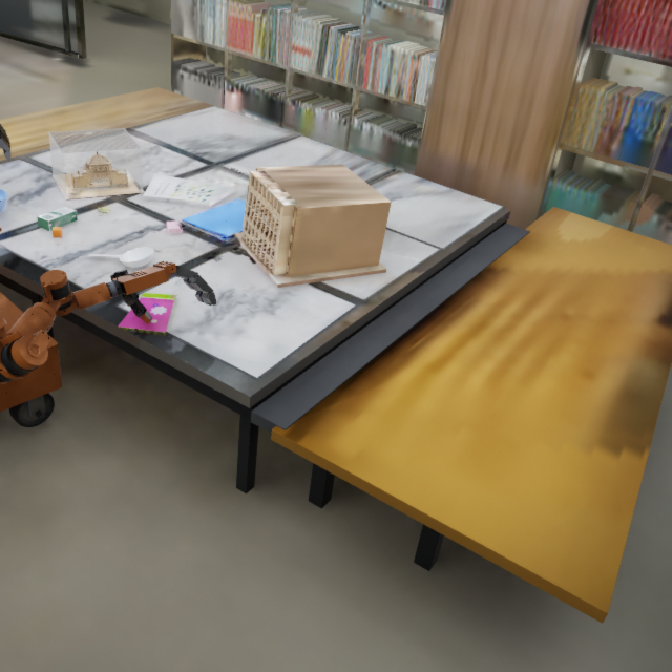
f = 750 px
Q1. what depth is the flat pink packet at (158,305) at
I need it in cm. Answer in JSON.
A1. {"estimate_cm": 229}

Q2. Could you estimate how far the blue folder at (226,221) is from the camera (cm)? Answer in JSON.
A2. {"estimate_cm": 284}

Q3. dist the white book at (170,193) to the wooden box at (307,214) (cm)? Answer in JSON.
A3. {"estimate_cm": 82}

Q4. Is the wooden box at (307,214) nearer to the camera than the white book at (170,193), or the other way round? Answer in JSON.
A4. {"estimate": "wooden box"}

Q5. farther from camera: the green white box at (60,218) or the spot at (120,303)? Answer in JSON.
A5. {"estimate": "green white box at (60,218)"}

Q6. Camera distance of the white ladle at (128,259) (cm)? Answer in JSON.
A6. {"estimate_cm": 251}

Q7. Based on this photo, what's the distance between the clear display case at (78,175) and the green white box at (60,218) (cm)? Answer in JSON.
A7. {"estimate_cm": 27}

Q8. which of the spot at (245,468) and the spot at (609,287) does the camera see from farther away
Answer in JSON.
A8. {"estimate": "spot at (609,287)"}

